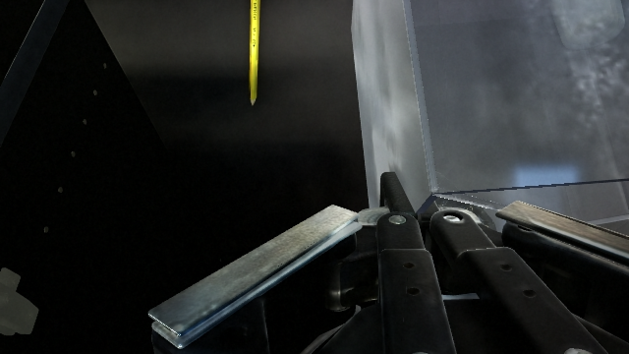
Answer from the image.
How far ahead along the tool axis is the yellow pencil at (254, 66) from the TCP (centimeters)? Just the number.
25.7
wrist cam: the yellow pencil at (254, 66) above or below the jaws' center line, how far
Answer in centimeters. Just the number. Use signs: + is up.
+0.7
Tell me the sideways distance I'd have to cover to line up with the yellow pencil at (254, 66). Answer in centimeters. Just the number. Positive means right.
-8.9
